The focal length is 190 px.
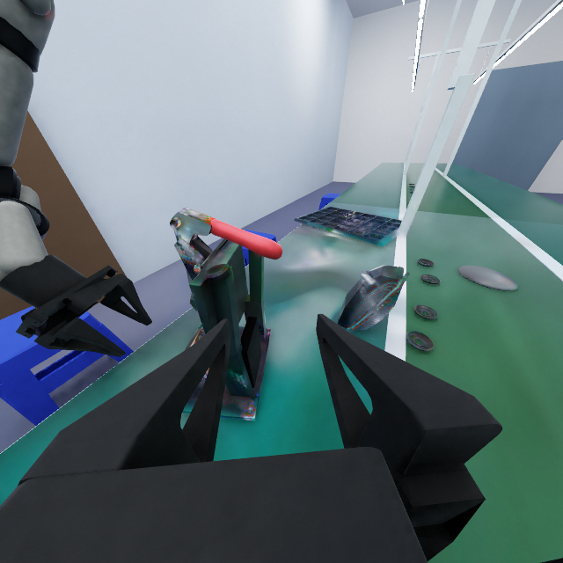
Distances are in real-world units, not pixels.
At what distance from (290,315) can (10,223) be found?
1.271 feet

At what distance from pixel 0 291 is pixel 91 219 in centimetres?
58.6

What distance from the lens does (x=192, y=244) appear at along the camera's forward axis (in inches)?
7.03

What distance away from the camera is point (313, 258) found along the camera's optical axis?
582 mm

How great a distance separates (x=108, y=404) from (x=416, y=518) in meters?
0.09

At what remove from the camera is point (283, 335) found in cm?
34.5

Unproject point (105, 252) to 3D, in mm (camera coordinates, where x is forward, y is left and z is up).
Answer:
(1374, 1285, 208)

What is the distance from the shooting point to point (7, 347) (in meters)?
0.57

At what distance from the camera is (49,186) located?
1074 mm

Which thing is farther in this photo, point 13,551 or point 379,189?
point 379,189

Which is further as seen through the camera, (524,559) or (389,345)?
(389,345)

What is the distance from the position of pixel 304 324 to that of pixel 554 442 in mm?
324

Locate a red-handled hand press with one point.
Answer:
(247, 358)

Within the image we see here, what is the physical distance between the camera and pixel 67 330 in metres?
0.21

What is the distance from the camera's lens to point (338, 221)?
839 mm

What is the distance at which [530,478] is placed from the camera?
0.637ft

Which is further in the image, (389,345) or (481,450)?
(389,345)

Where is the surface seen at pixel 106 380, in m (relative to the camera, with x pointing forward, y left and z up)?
(0.283, 0.262, -0.149)
